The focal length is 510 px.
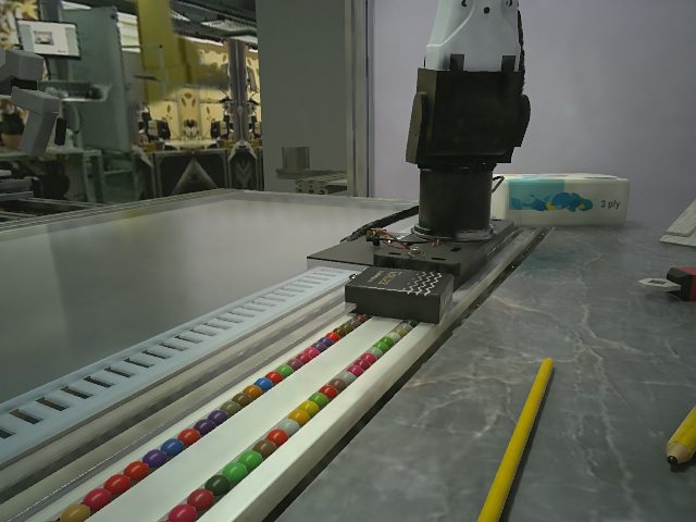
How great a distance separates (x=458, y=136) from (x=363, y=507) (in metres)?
0.306

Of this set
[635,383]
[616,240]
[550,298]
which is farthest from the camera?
[616,240]

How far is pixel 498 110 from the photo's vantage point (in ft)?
1.275

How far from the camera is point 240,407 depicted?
219 mm

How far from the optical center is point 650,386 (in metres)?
0.222

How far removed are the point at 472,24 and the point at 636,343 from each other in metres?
0.242

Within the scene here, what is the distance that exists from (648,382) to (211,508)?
18.8 cm

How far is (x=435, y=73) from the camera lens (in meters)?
0.377

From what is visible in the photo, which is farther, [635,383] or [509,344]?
[509,344]

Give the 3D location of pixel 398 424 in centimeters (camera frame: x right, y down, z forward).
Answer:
(1.9, 6.2, 19.6)

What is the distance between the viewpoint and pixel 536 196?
576 millimetres

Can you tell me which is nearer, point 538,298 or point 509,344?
point 509,344

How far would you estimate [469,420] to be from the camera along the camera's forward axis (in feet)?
0.650

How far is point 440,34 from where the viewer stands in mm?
381

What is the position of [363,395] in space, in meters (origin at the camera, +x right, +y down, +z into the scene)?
(0.007, 0.059, 0.227)

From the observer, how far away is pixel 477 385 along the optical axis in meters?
0.225

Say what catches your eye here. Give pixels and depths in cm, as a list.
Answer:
- yellow bent rod [494,500]: 14.6 cm
- small black box [370,298]: 31.5 cm

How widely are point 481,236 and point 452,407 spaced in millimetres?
250
